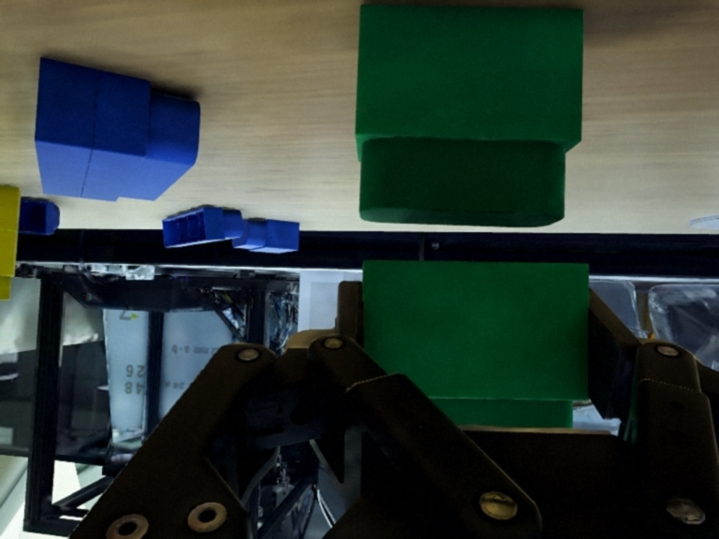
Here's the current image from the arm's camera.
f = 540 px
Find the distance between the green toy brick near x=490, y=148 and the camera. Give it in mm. The depth is 152 mm.
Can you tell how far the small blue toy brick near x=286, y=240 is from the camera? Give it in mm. It's roughly 599 mm from the lens.
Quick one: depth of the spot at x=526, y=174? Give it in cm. Depth: 15.1 cm.
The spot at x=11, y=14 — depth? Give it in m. 0.168 m from the camera.
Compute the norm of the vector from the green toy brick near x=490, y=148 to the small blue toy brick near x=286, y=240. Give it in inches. ~18.2 in
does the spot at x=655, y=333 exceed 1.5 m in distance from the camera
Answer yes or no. no
